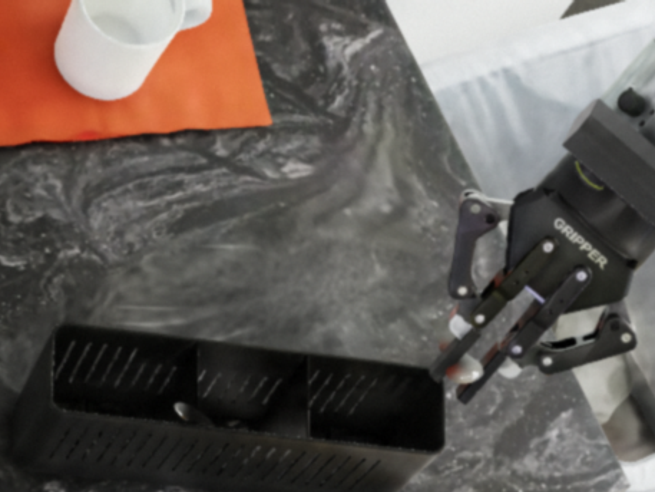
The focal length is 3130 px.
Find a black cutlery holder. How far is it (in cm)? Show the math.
Pixel: (409, 410)
Edge pixels: (20, 393), (446, 438)
Size in pixels = √((446 - 20)² + (438 - 393)²) = 428 px
Actual size ≈ 27.2 cm
Depth = focal length · actual size / size in pixels = 3130 · 27.2 / 428 = 198.9 cm
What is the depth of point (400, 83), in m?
2.218
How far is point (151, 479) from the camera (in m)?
2.016
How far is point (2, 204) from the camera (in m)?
2.065
